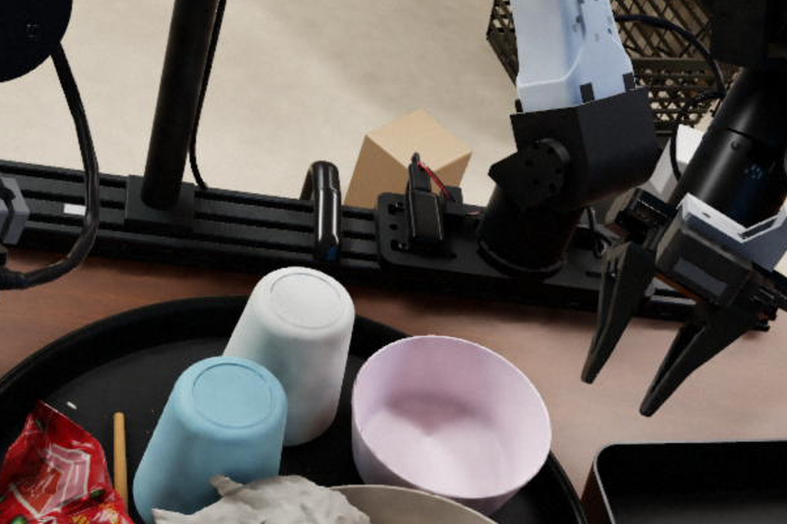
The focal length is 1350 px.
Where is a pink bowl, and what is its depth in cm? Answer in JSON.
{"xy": [484, 421], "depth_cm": 84.2}
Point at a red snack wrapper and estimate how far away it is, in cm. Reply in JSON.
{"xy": [42, 471], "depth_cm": 69.9}
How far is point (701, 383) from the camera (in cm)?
95.5
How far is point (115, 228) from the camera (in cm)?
84.8
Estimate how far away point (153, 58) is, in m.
2.176
